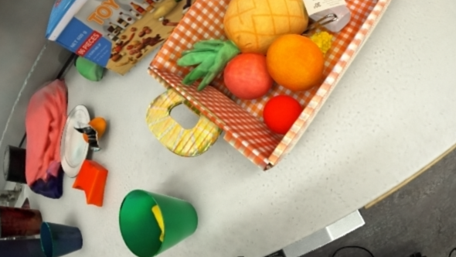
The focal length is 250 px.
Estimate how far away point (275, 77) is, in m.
0.236
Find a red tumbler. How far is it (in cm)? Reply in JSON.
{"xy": [22, 217], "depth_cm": 47.1}
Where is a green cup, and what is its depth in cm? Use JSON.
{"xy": [147, 227], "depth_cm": 29.9}
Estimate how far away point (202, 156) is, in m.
0.325
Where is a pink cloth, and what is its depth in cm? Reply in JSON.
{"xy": [38, 124], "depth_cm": 51.0}
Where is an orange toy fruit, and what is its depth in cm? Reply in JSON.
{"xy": [286, 57], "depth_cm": 21.5}
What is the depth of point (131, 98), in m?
0.406
